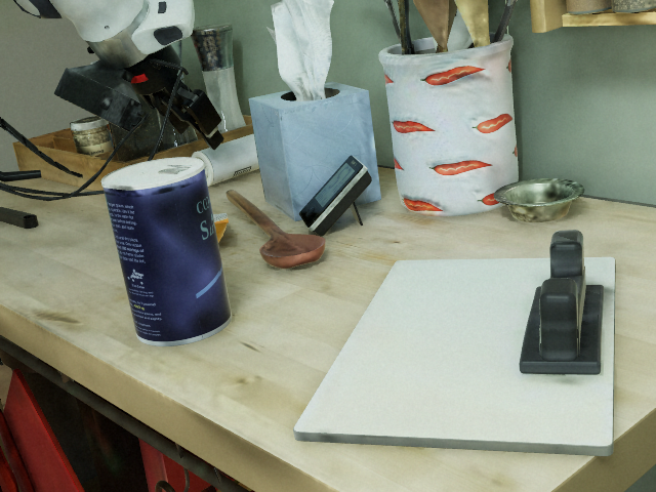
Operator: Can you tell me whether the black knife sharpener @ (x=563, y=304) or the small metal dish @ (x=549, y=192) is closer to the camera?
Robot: Should be the black knife sharpener.
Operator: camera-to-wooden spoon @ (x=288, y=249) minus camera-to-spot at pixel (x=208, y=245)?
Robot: The wooden spoon @ (x=288, y=249) is 7.0 inches farther back.
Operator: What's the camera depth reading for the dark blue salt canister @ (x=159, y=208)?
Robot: Its depth is about 28.1 inches.
